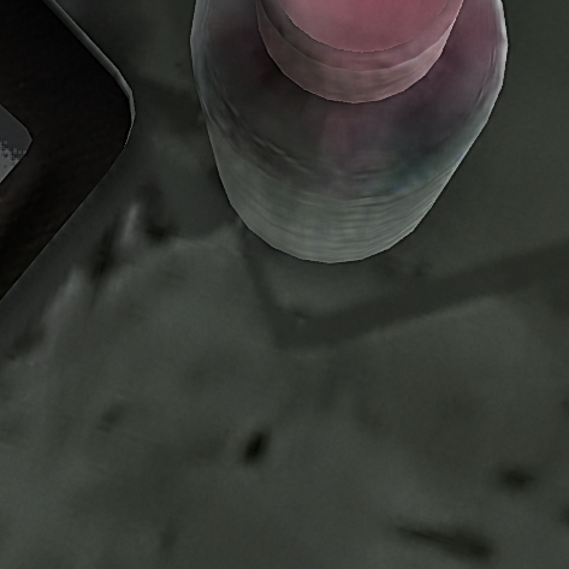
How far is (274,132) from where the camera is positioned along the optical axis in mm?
171

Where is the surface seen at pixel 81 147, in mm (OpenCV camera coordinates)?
(-34, -23, 236)

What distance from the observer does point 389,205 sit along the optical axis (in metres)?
0.188

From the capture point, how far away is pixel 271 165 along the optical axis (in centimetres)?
17.6

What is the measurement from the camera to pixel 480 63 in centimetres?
17.1

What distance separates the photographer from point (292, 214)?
20.0 centimetres

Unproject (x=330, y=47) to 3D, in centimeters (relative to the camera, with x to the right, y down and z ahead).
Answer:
(0.5, -2.5, 14.7)

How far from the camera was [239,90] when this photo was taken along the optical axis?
0.171 meters

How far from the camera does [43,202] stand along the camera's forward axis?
0.774 ft

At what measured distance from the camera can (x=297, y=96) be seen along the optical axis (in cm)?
16.9

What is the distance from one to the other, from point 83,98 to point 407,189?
0.073 m

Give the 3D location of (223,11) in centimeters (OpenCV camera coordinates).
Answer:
(-0.7, -3.3, 17.2)

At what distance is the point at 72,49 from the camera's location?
0.742ft
